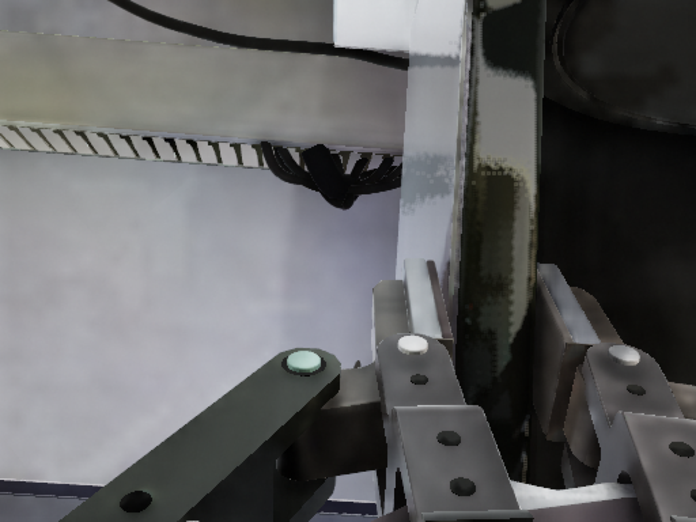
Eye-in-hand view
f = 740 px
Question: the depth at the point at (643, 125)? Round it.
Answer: The camera is 10 inches from the point at (643, 125).

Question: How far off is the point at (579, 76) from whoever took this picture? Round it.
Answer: Roughly 8 inches from the viewpoint.

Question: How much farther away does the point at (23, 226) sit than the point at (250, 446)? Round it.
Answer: About 14 inches.

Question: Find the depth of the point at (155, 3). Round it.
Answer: Maybe 19 inches.

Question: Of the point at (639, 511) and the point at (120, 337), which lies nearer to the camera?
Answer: Closer: the point at (639, 511)

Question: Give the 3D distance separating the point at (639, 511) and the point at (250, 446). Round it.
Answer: Straight line: 2 inches.

